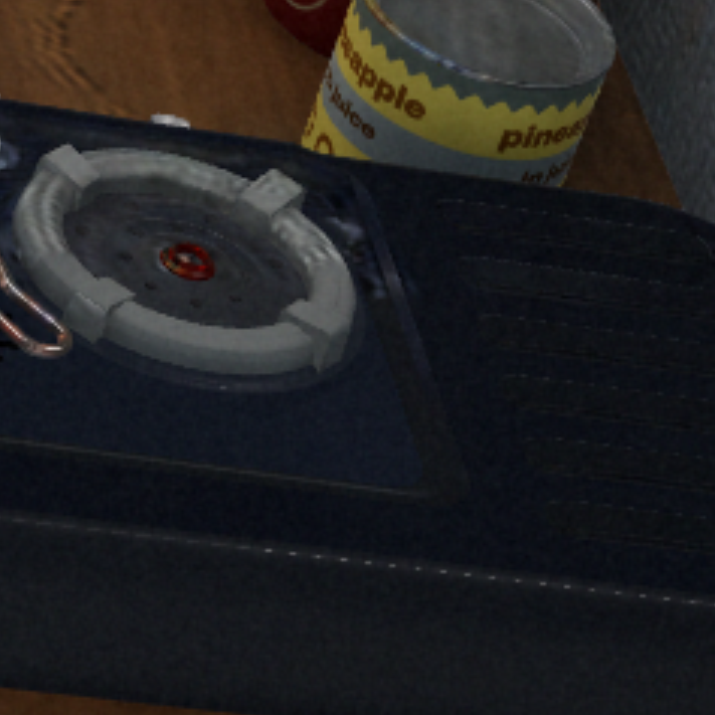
From where the picture was taken, the spot at (610, 629) is about 1.3 m away.
Seen from the camera, the spot at (257, 713) lies at a depth of 1.3 m.
The spot at (300, 348) appears at a camera distance of 1.3 m.
